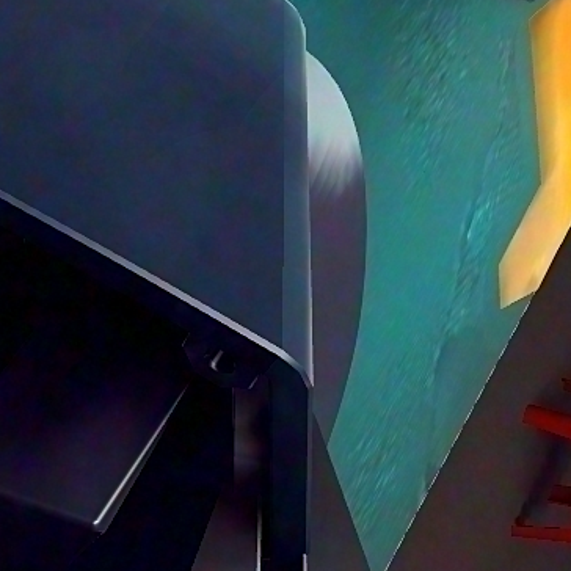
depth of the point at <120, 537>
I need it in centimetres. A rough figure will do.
I'd say 17 cm.
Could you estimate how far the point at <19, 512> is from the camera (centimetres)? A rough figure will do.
Around 16 cm.
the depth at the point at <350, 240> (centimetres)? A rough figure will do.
Looks like 31 cm.
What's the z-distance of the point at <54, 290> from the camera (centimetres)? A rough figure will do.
The point at <54, 290> sits about 19 cm away.
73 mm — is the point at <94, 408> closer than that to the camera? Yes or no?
No
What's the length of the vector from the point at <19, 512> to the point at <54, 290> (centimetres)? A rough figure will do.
3 cm
